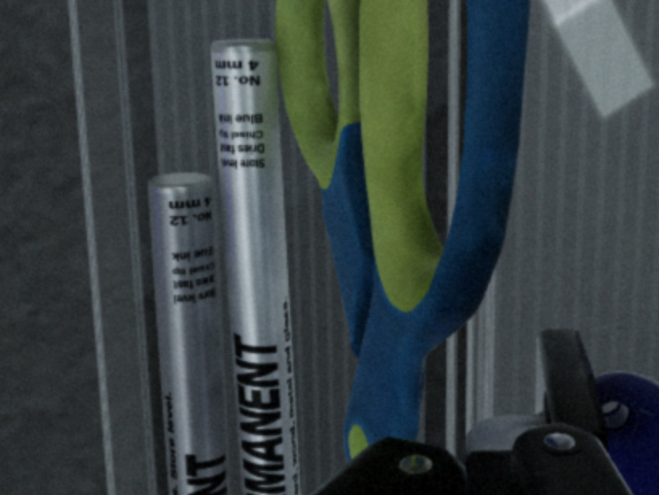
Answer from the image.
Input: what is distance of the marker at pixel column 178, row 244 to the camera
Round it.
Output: 20 centimetres
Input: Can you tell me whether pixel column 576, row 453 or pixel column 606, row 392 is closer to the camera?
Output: pixel column 576, row 453
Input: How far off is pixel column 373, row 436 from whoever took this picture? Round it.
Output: 17 centimetres
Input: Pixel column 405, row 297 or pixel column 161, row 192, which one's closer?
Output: pixel column 405, row 297
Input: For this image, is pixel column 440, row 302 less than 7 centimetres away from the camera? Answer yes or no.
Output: no
